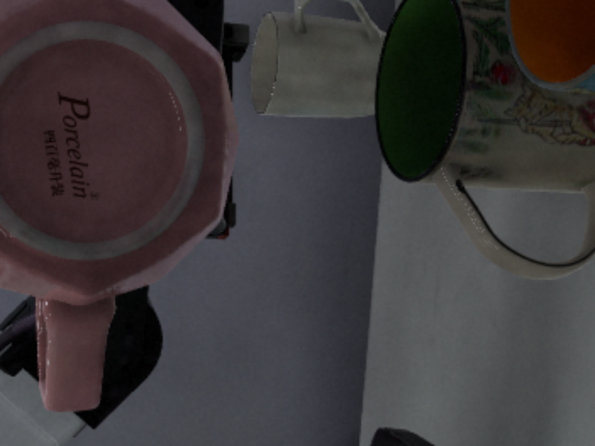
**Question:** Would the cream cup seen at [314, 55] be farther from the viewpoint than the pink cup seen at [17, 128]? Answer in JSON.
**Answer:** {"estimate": true}

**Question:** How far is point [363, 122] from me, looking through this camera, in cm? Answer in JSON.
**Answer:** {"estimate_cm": 86.0}

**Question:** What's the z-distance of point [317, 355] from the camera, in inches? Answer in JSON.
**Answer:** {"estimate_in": 34.3}

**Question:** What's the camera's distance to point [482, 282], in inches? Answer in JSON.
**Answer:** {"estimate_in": 24.6}

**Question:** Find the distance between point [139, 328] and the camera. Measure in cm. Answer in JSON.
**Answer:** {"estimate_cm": 42.6}

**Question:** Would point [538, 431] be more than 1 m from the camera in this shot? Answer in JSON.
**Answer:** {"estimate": false}

